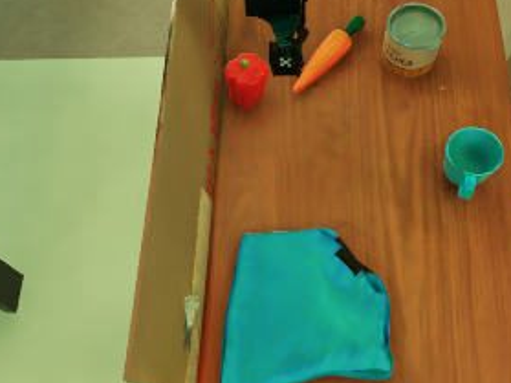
Could you estimate how far the orange carrot is from the camera? Use inches. No need to be exact.
=> 25 inches
Looking at the picture, what's the actual width of the red bell pepper? Use inches. No need to be exact.
=> 2 inches
For the blue folded cloth, is its width over 3.9 inches?
=> yes
